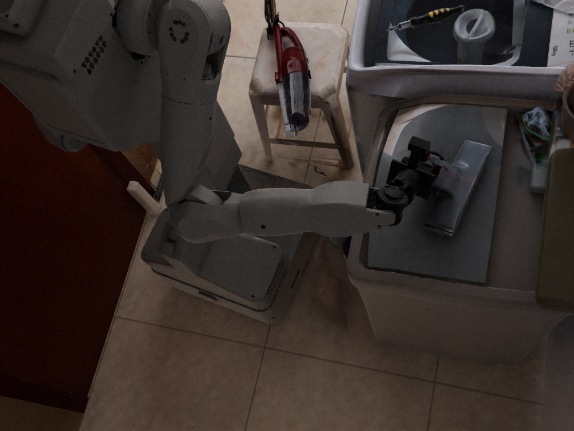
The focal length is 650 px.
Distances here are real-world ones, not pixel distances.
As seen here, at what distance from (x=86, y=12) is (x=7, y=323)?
119.6 centimetres

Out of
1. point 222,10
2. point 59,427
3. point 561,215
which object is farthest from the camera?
point 59,427

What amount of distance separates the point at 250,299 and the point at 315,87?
75.7 cm

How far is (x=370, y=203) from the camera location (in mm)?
1423

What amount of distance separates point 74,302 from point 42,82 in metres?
1.285

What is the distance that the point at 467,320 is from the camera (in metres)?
1.732

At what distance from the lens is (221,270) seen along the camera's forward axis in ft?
6.957

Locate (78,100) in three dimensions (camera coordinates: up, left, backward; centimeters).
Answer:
(21.5, 39.0, -122.5)

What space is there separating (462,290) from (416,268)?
11.8 cm

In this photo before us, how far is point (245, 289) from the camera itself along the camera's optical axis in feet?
7.019

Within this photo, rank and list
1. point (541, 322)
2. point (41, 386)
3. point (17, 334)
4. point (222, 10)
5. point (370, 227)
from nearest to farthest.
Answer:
point (222, 10) → point (370, 227) → point (541, 322) → point (17, 334) → point (41, 386)

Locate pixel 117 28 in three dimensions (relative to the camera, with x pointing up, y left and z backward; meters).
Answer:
(0.363, 0.328, -1.270)

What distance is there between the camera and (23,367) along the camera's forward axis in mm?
2072

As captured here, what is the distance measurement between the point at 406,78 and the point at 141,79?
2.317 ft

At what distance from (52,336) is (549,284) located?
5.206 ft

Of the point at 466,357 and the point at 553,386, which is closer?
the point at 553,386

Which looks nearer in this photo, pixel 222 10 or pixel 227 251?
pixel 222 10

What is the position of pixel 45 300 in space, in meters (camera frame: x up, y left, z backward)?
(-0.277, 0.788, -2.133)

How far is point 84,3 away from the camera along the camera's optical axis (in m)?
1.095

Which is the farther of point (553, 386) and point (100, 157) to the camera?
point (100, 157)

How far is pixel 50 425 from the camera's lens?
2265 millimetres

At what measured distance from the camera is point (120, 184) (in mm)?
2494

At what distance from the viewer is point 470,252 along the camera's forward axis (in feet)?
4.976
